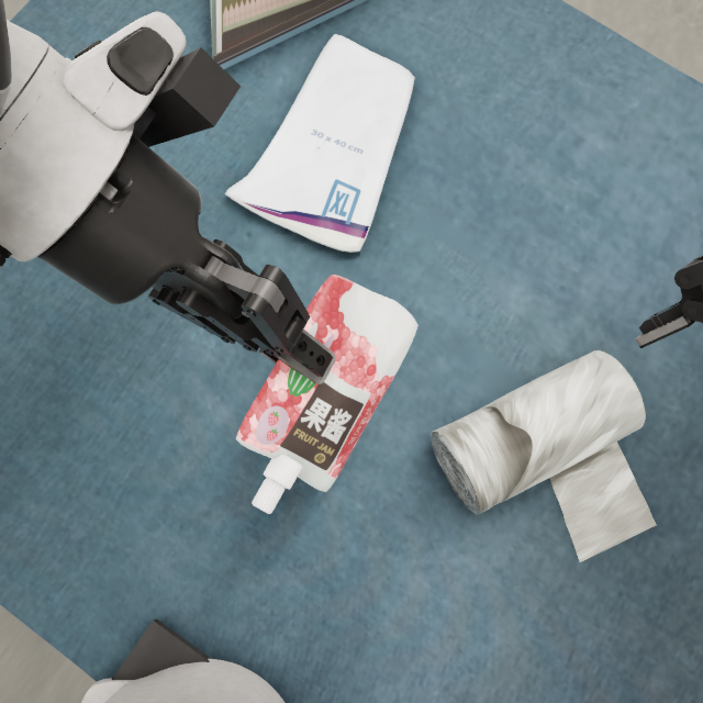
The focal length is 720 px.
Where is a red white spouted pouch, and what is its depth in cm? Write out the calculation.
Location: (366, 348)
Edge pixels: (272, 479), (377, 294)
Span in the image = sqrt((377 - 272)^2 + (479 - 294)^2) = 213 px
Physical span ≈ 13.6 cm
Distance from the camera = focal length * physical span / span in the image = 720 * 13.6 / 213 = 46.0 cm
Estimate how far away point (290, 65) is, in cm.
64.5
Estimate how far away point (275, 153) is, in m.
0.604
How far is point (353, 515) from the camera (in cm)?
54.2
